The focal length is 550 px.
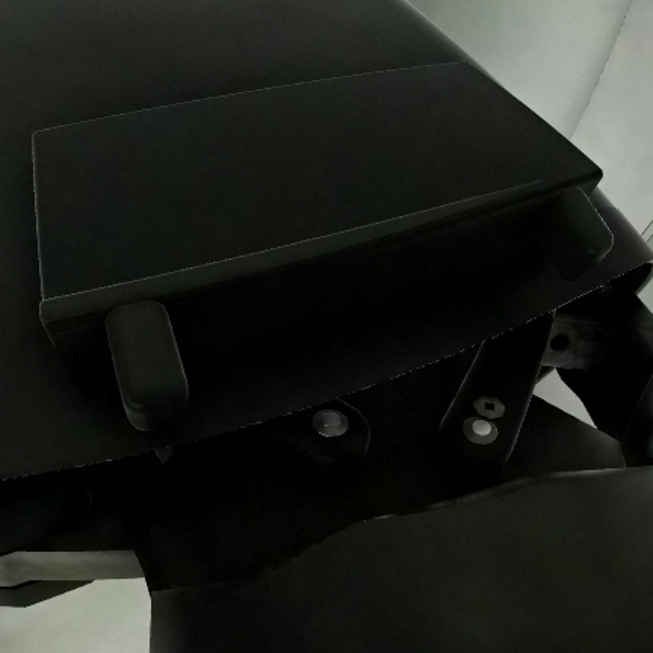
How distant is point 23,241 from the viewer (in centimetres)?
7.7

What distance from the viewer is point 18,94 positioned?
9.4 cm

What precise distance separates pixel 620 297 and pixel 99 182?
0.395 ft

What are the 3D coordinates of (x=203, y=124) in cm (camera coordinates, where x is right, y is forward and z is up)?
(-1.8, 7.7, 3.1)

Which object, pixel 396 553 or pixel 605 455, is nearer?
pixel 396 553

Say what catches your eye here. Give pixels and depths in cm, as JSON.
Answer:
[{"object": "black landfill bin", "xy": [242, 272], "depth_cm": 6.0}]

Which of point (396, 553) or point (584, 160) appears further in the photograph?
point (584, 160)

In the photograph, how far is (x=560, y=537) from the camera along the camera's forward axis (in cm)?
4.1

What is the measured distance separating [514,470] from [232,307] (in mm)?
51

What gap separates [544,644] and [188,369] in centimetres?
5.6

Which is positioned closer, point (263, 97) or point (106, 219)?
point (106, 219)

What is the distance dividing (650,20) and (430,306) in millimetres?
340

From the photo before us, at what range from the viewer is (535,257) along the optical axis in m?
0.097

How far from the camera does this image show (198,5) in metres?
0.124

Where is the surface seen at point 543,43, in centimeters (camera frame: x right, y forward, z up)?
(14.3, 28.8, 16.1)

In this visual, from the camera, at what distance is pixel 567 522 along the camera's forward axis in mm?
43

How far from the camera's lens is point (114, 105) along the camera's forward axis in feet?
0.319

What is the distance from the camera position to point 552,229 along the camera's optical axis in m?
0.081
